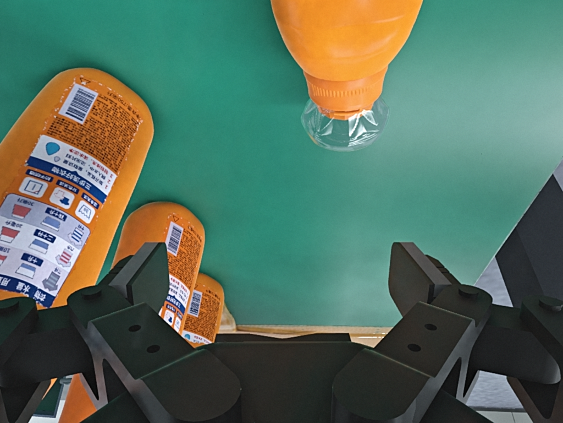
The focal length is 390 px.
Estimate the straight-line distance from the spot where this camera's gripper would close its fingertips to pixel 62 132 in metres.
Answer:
0.189

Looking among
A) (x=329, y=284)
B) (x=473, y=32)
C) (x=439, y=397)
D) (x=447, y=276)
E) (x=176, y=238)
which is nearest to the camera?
(x=439, y=397)

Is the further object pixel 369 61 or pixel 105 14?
pixel 105 14

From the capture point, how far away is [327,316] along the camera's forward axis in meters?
0.632

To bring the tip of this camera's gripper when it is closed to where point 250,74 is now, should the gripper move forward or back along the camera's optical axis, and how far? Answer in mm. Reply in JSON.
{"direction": "forward", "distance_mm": 151}

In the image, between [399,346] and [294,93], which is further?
[294,93]

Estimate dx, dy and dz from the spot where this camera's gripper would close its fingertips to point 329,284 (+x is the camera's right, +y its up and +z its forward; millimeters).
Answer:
(68, -84, 397)

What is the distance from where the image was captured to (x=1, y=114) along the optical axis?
34.9 cm

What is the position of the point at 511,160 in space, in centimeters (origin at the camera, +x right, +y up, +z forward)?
(21.3, 4.7, 36.4)

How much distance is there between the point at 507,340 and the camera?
0.330 ft

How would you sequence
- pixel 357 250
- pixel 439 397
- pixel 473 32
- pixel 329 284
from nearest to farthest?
pixel 439 397 < pixel 473 32 < pixel 357 250 < pixel 329 284

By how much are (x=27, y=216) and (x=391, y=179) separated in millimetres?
305

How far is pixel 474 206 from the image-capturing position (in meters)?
0.415

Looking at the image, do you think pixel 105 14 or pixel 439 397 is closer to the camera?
pixel 439 397

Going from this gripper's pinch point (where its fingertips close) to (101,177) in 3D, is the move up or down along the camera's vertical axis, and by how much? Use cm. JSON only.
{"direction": "up", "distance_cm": 4.2}

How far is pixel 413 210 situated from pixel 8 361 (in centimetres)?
39.1

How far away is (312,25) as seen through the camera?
0.208 metres

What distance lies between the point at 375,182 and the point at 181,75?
0.680 ft

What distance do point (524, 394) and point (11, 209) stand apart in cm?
24.7

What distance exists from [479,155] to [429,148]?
0.047 m

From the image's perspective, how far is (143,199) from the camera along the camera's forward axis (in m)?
0.430

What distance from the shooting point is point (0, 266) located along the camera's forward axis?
0.204m

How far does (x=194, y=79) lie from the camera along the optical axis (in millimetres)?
313

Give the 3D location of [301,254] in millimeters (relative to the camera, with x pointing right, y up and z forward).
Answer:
(25, -54, 498)

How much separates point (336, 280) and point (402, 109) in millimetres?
283

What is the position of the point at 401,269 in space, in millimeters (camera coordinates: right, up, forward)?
(42, -20, 138)

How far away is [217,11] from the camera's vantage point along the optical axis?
272 mm
